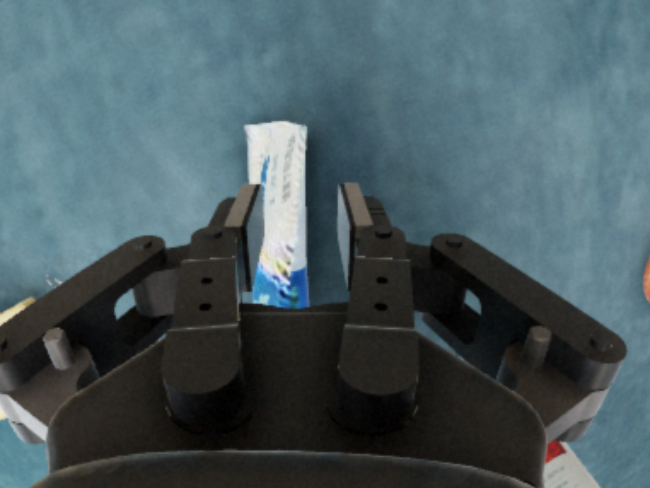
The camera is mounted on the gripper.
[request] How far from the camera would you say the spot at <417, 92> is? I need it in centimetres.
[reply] 25.3 centimetres
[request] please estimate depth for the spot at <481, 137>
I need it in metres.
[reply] 0.261 metres
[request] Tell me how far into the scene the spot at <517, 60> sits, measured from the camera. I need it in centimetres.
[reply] 24.8 centimetres
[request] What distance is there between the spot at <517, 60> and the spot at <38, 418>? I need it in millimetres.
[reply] 293 millimetres
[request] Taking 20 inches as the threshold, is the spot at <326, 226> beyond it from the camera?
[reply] no
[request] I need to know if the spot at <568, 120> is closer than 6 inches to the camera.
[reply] no
